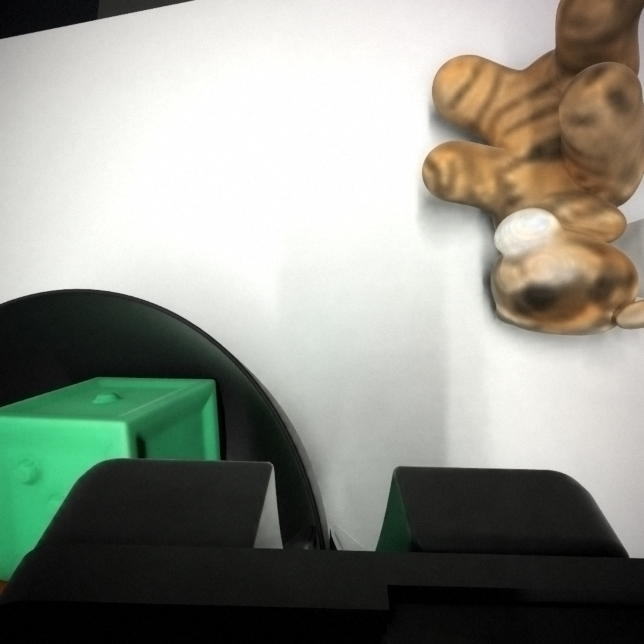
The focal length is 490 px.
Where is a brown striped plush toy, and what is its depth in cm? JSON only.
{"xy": [582, 160], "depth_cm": 18.3}
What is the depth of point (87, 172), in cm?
31.0
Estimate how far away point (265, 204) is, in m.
0.28
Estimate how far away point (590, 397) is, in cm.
22.6
